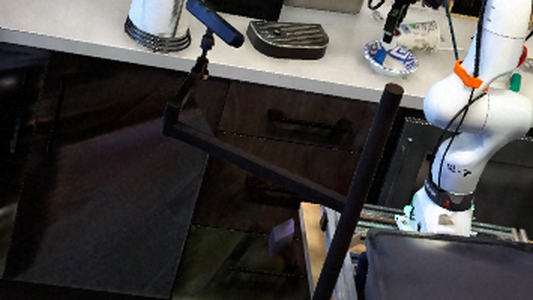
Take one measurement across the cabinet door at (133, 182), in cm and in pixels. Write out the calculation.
Real size ≈ 44.8 cm
Edges: (27, 160), (198, 196)
Size in pixels = √((198 − 27)² + (196 − 160)²) = 175 px
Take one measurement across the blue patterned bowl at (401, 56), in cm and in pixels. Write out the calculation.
Real size ≈ 14.7 cm
Edges: (363, 51), (417, 69)
Size in pixels = √((417 − 363)² + (69 − 51)²) = 57 px
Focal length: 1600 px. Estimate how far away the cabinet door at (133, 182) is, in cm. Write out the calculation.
Distance = focal length × real size ÷ size in pixels = 1600 × 44.8 ÷ 175 = 409.6 cm
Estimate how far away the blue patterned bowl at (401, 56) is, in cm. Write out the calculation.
Distance = focal length × real size ÷ size in pixels = 1600 × 14.7 ÷ 57 = 412.6 cm
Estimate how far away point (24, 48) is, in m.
3.871
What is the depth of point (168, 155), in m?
4.102
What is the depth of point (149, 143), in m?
4.073
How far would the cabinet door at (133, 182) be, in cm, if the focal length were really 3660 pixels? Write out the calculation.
Distance = focal length × real size ÷ size in pixels = 3660 × 44.8 ÷ 175 = 937.0 cm
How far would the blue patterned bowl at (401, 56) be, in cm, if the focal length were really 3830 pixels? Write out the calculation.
Distance = focal length × real size ÷ size in pixels = 3830 × 14.7 ÷ 57 = 987.7 cm
